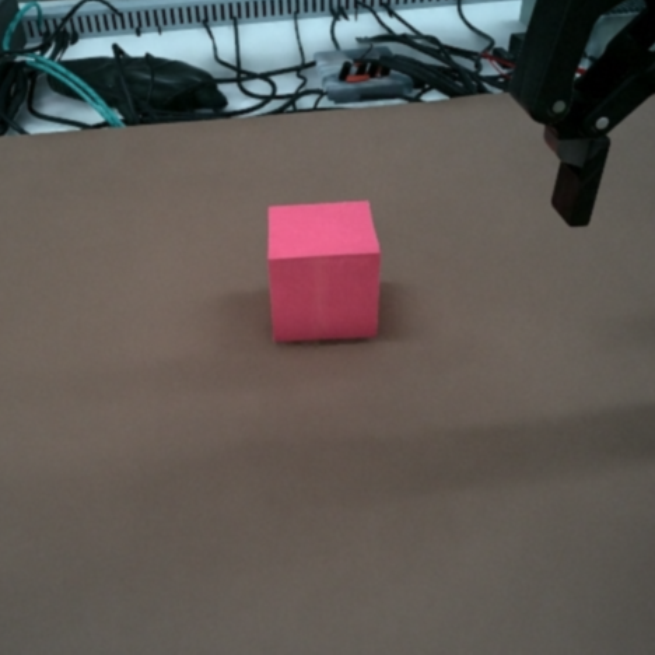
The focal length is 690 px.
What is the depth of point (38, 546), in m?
0.306
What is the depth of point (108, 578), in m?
0.291
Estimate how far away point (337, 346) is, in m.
0.403
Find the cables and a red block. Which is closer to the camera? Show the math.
Cables: at (32, 70), depth ~ 86.0 cm
Red block: at (308, 258), depth ~ 37.3 cm
Depths: 37.3 < 86.0
Closer to the camera: red block
